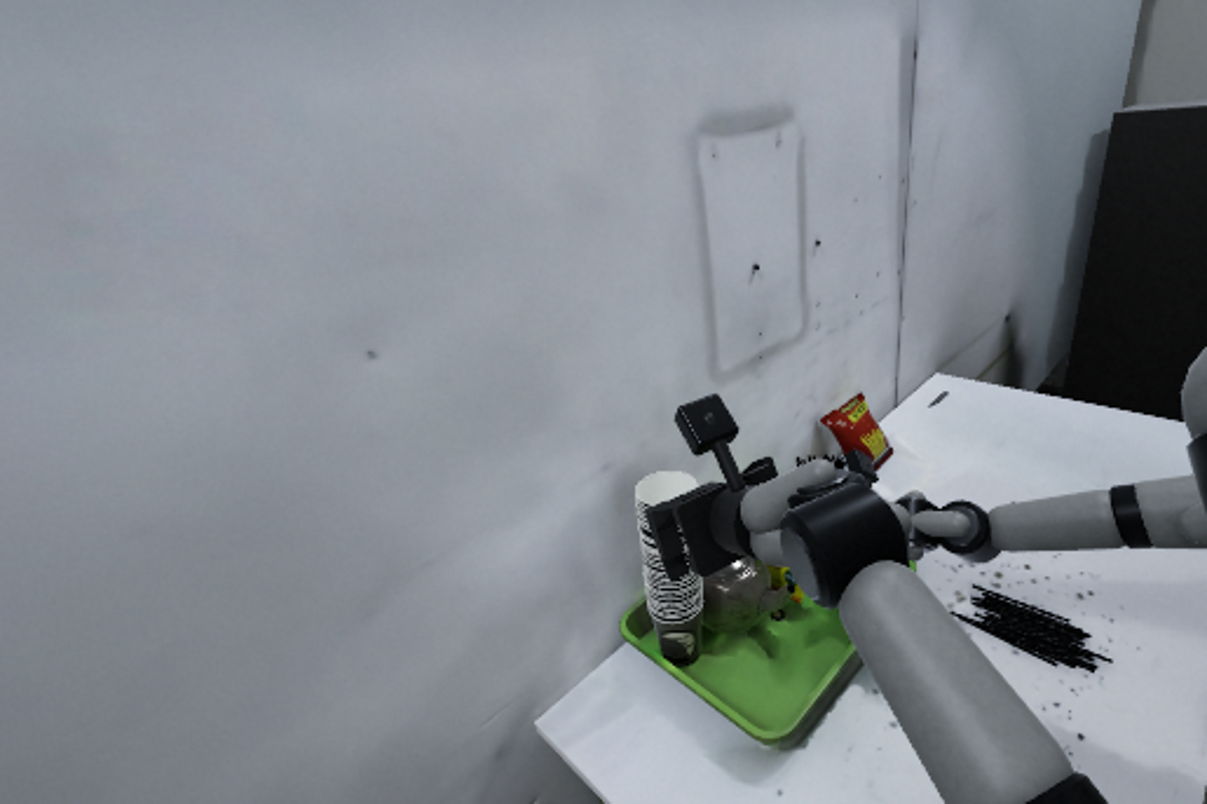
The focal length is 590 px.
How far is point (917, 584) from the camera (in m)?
0.330
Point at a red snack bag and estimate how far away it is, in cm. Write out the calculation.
Position in the image: (865, 432)
Edge pixels: (841, 407), (880, 466)
Span in the image = sqrt((880 - 841)^2 + (466 - 407)^2) = 71 px
Actual span: about 13.6 cm
Depth = focal length * actual span / span in the image = 590 * 13.6 / 71 = 113.0 cm
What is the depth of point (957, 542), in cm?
67.7
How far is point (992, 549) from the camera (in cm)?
68.0
